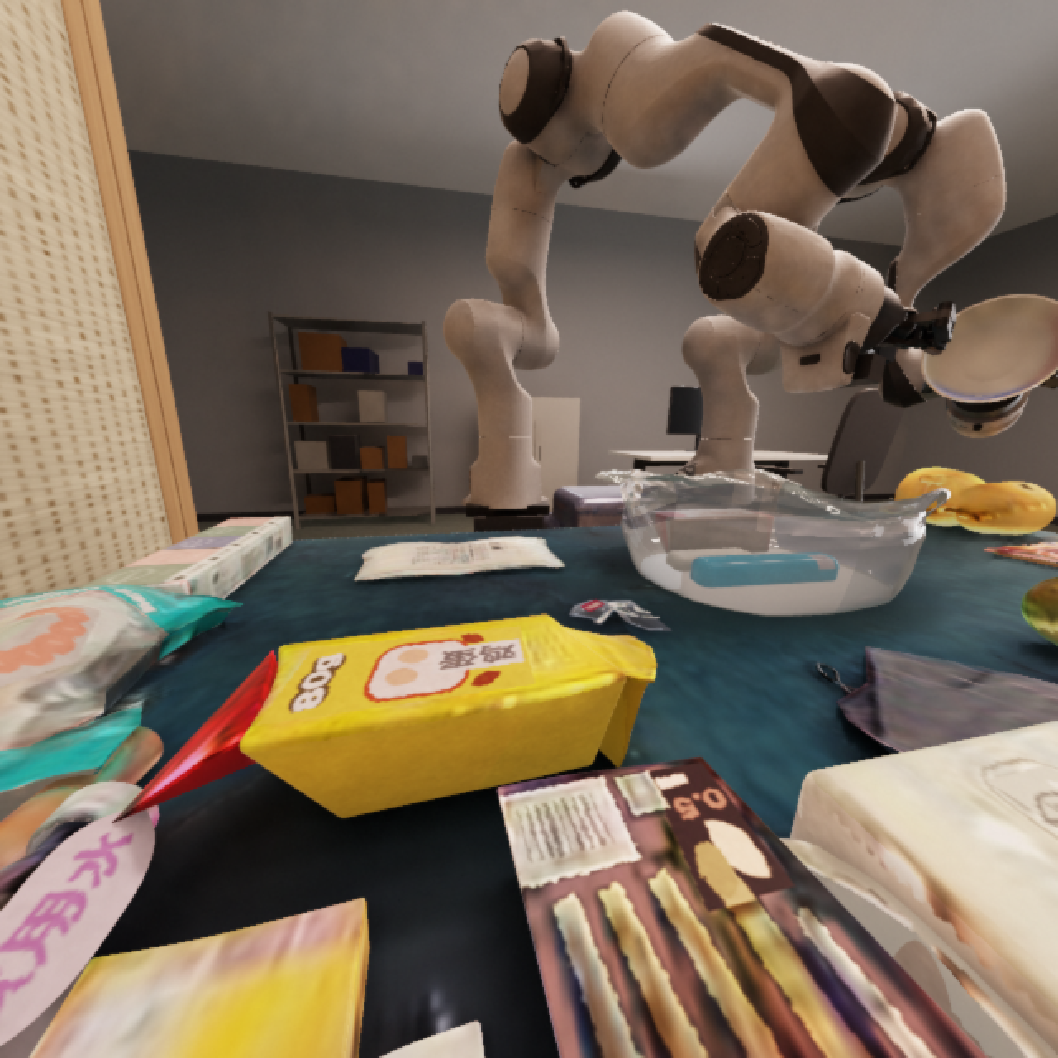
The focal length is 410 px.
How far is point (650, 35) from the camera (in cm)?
47.5
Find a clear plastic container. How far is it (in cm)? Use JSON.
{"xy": [802, 534], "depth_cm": 35.6}
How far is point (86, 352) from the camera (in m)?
0.764
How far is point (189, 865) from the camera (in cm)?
16.3
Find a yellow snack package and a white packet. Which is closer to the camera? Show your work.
Yellow snack package: at (505, 726), depth ≈ 16.6 cm
White packet: at (390, 557), depth ≈ 50.2 cm
Compare the depths: 16.6 < 50.2
Closer: yellow snack package
